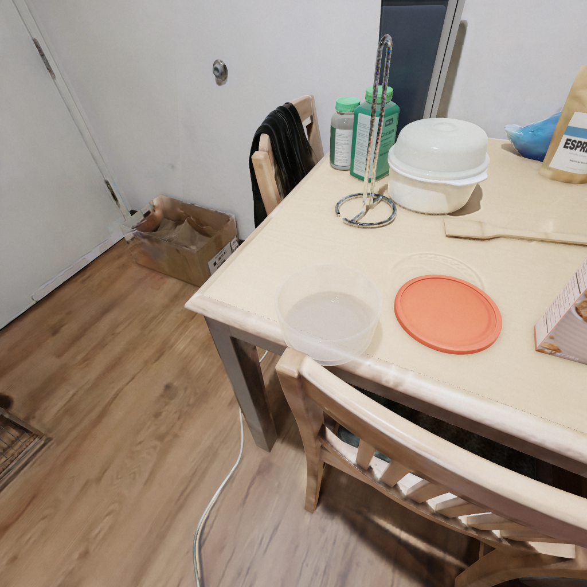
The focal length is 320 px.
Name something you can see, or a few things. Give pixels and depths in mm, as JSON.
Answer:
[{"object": "brown carton", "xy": [188, 235], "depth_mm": 1667}, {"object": "wooden spatula", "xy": [477, 230], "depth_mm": 649}, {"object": "metal paper towel holder", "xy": [373, 114], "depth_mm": 572}, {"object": "domed white lid", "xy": [415, 145], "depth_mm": 640}, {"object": "clear bowl", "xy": [310, 298], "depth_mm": 540}, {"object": "white lidded container", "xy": [447, 195], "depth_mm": 665}]

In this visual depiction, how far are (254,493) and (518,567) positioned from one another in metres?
0.709

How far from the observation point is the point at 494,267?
1.921 ft

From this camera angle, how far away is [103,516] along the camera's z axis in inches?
40.09

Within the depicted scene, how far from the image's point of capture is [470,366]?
1.484 ft

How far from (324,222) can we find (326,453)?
19.87 inches

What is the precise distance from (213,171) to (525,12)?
123.0 cm

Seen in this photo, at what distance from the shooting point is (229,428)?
1.189 metres

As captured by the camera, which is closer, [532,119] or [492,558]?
[492,558]

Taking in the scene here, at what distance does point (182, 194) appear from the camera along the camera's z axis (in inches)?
70.20

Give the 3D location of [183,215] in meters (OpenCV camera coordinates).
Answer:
(-0.621, -0.440, 1.835)

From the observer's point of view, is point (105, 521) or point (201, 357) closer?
point (105, 521)

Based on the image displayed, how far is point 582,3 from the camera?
2.397ft

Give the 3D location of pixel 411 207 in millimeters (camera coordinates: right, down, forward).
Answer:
(260, -190, 712)

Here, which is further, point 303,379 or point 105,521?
point 105,521

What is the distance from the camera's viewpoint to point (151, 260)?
176.2 cm

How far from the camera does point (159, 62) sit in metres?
1.301

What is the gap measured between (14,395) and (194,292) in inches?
32.89
